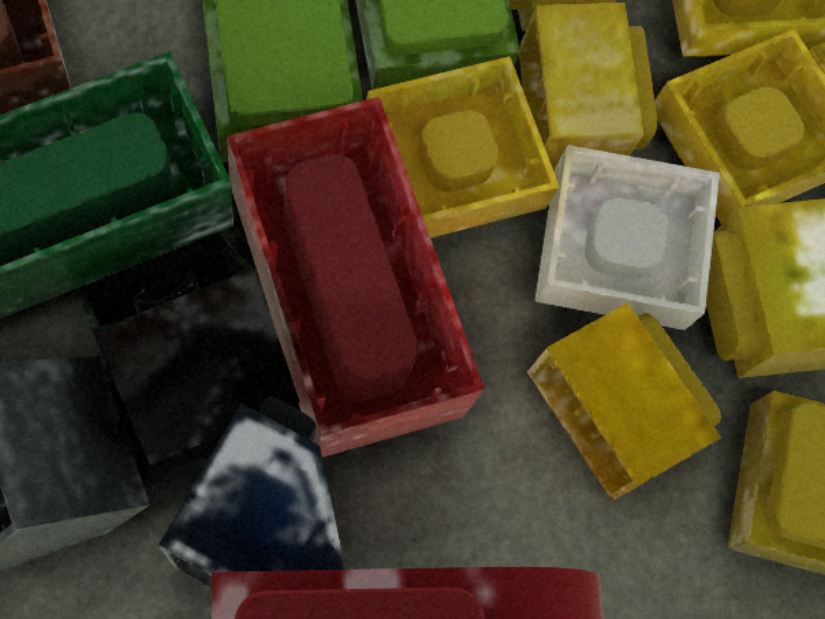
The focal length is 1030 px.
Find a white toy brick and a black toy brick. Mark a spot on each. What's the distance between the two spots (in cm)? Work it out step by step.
White toy brick: pixel (618, 226), depth ≈ 21.2 cm
Black toy brick: pixel (205, 316), depth ≈ 19.0 cm
Offset in the image plane ≈ 8.6 cm
Depth offset = 21.2 − 19.0 = 2.2 cm
Distance = √(offset in the image plane² + depth offset²) = √(8.6² + 2.2²) = 8.9 cm
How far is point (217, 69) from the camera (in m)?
0.223
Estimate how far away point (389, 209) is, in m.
0.217
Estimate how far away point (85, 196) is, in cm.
20.2
